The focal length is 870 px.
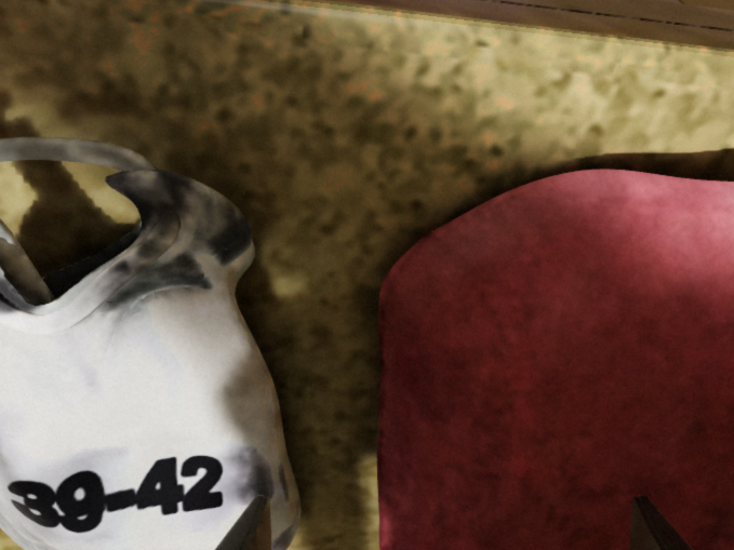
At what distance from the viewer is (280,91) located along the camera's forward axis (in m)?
0.19

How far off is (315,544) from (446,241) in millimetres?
116

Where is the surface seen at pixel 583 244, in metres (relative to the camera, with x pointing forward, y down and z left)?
(0.191, -0.007, -0.048)

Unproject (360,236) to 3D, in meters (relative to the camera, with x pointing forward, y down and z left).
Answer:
(0.207, -0.009, 0.001)

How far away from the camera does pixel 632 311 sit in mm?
192

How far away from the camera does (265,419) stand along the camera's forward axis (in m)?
0.21

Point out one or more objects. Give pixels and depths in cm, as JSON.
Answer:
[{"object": "tucked socks", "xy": [103, 397], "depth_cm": 18.5}]

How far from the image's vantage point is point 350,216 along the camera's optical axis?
20.4 cm

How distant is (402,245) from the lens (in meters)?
0.21

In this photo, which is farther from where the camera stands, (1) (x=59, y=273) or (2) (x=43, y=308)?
(1) (x=59, y=273)

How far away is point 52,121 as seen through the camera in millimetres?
191

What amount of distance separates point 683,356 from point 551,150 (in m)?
0.06

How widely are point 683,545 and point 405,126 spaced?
0.336ft

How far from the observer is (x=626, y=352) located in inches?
7.67

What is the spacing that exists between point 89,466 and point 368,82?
0.349 feet

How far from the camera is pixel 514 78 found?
7.34 inches

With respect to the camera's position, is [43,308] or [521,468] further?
[521,468]

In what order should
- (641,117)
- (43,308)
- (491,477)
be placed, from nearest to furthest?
1. (43,308)
2. (641,117)
3. (491,477)
